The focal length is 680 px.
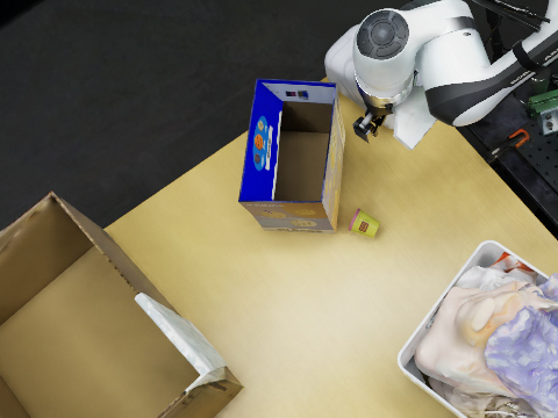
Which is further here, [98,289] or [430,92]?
[98,289]

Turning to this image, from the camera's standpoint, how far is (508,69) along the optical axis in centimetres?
86.3

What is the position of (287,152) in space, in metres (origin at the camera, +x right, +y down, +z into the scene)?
(0.020, -0.126, 1.517)

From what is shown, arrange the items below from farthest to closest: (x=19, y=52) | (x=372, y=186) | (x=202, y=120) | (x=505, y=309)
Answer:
1. (x=19, y=52)
2. (x=202, y=120)
3. (x=372, y=186)
4. (x=505, y=309)

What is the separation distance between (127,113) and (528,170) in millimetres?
1540

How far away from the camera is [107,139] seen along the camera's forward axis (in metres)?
2.461

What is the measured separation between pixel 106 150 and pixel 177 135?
10.22 inches

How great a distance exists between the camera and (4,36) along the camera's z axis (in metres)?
2.690

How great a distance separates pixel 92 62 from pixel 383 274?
1.651m

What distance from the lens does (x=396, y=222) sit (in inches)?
56.12

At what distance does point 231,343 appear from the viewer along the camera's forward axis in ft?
4.577

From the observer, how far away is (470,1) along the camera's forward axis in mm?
2422

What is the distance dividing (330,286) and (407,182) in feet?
0.915

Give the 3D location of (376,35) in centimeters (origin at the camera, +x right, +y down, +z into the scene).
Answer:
(12.9, -23.0, 89.5)

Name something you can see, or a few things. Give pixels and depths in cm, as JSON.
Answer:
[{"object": "purple checked cloth", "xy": [542, 347], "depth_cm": 110.0}, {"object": "blue snack box", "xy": [307, 135], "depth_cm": 152.4}, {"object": "white plastic bin", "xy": [487, 256], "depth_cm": 128.2}, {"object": "yellow tub", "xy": [369, 226], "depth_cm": 138.9}, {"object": "pale pink cloth", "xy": [459, 348], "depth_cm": 114.6}]

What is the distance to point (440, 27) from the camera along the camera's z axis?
90.5cm

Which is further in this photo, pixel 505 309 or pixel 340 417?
pixel 340 417

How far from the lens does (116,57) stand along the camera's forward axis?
101.40 inches
